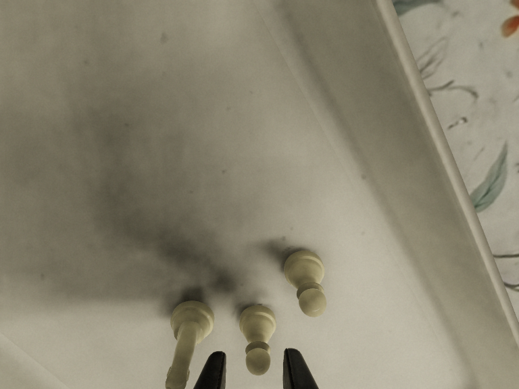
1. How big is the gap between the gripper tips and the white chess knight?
2.6 centimeters
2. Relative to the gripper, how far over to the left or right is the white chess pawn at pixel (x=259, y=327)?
right by 0.2 centimeters
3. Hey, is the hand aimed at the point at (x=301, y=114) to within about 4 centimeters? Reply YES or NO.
NO
